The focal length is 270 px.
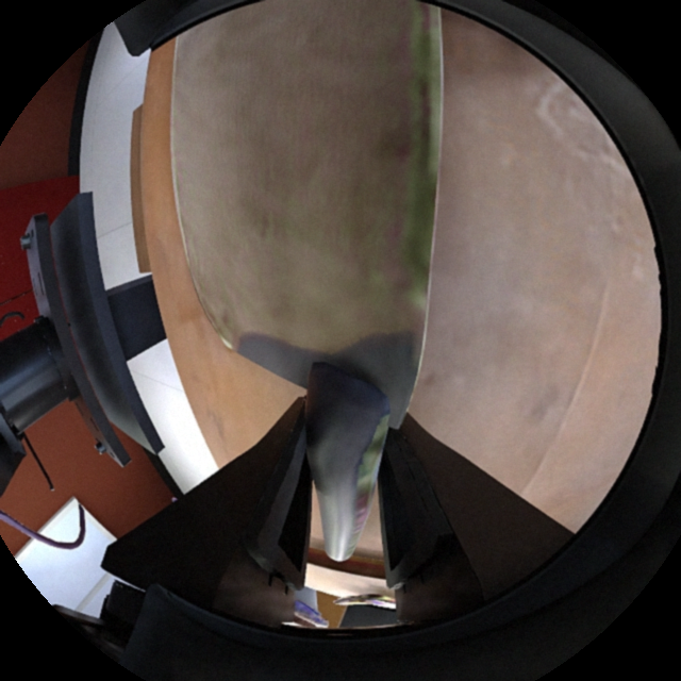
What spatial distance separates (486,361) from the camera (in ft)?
0.26

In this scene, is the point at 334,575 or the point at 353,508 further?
the point at 334,575

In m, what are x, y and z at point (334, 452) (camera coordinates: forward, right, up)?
(0.067, -0.002, -0.029)

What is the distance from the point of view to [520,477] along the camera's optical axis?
93 millimetres

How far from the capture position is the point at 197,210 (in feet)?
0.26

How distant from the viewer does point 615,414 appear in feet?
0.22

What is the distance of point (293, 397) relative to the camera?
11.4 centimetres

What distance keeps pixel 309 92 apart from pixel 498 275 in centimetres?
6.8

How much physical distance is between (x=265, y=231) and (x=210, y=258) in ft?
0.12

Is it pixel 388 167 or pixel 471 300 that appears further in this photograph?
pixel 471 300

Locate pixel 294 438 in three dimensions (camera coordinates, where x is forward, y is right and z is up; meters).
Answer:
(0.063, -0.011, -0.024)

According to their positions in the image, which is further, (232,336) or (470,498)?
(232,336)

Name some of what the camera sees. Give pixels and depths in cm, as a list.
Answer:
- dark cleaver (319, 158): 4.2 cm

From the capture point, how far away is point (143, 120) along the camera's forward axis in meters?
0.08

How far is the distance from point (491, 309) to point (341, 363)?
0.05 metres

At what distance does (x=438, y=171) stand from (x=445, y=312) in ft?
0.17

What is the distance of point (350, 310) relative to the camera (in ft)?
0.18

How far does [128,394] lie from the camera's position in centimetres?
15.6
